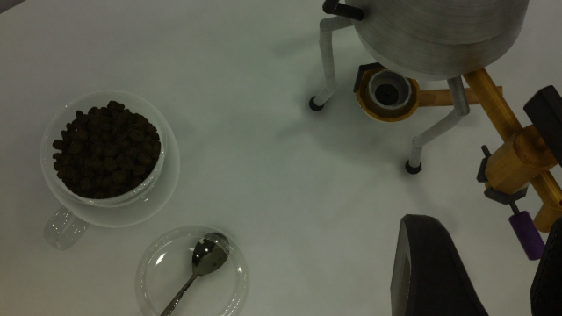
Distance of the clear coffee cup at column 110, row 214 relative to the silver metal pot at column 463, row 34? -> 0.262 m
Can you estimate how far the surface at column 249, row 237 is from the surface at column 394, row 270? -> 0.371 m
camera-to-surface at column 504, row 262 minus camera-to-silver metal pot at column 463, row 34? -> 0.164 m
is the camera less than 0.3 m away from the clear coffee cup at column 110, row 214 -> No
Estimate how far from the lens the surface at column 394, row 270 is. -> 0.123 m
How much distance separates the camera from the surface at column 279, row 207? -> 0.498 m
